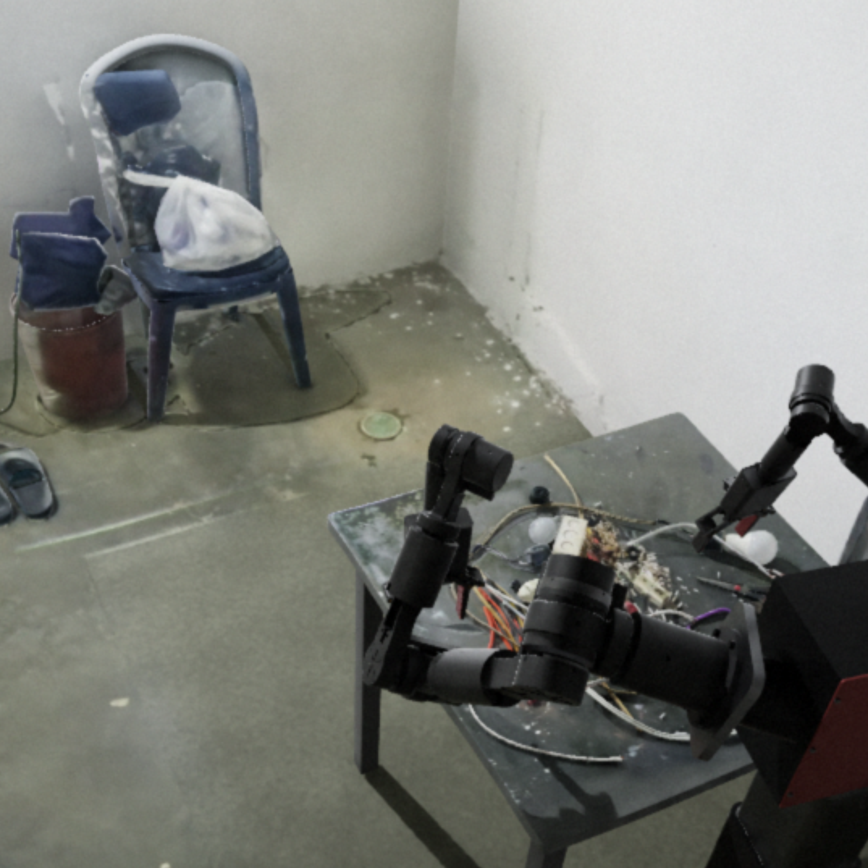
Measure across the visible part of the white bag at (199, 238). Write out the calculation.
Actual size ≈ 23.4 cm
Endpoints: (197, 269), (203, 182)
Size in pixels = √((203 − 197)² + (269 − 182)²) = 87 px
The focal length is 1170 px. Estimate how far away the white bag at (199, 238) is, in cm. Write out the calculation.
Distance from the camera = focal length × actual size / size in pixels = 1170 × 23.4 / 87 = 314.7 cm
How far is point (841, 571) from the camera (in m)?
1.45
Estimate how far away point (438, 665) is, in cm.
155.6
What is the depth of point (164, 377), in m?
3.43
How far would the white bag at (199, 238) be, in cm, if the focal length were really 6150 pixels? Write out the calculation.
Distance from the camera = focal length × actual size / size in pixels = 6150 × 23.4 / 87 = 1654.1 cm
